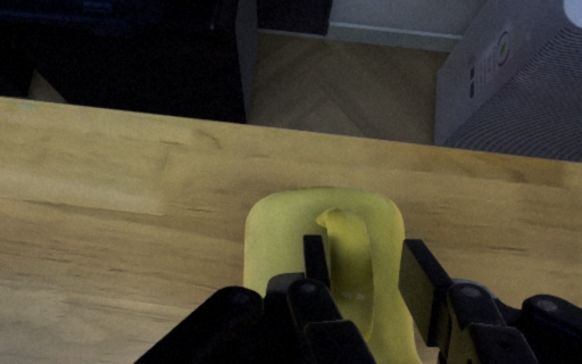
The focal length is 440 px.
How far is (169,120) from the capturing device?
1.009 feet

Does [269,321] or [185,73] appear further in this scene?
[185,73]

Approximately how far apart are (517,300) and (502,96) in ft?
1.898

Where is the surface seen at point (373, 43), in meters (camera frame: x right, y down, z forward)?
(0.210, -0.352, 1.124)

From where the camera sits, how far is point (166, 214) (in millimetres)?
290

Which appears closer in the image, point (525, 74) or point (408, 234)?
point (408, 234)

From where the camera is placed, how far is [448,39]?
1.078 m

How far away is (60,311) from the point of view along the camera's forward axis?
0.889 ft

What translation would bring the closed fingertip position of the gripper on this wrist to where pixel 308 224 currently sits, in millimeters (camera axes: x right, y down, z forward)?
(-19, -10, 34)

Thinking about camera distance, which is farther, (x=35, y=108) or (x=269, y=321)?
(x=35, y=108)

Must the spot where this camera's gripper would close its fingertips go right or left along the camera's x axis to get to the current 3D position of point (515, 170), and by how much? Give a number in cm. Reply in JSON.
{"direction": "right", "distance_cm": 13.0}

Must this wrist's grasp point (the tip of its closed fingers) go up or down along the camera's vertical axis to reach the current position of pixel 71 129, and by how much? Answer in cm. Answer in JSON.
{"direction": "up", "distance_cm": 6.6}

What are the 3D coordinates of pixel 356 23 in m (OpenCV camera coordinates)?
(0.158, -0.384, 1.069)

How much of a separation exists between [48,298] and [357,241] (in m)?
0.211

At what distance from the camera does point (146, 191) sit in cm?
29.3

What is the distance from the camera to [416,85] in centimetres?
110.0

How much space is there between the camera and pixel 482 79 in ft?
2.674

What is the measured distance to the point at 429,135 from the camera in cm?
106.3

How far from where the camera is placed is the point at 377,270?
20.1 cm

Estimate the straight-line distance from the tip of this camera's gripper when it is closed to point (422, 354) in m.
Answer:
0.139

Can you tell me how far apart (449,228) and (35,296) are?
0.268 meters

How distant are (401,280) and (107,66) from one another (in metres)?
0.806

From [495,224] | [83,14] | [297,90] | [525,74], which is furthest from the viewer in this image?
[297,90]

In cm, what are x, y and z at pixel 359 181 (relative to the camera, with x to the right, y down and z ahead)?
(4.7, 0.0, 30.1)

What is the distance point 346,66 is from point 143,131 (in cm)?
87.4

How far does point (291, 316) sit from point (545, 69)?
71.1cm

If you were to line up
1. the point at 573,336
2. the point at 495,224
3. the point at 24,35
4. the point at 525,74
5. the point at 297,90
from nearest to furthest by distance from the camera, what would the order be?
the point at 573,336, the point at 495,224, the point at 525,74, the point at 24,35, the point at 297,90
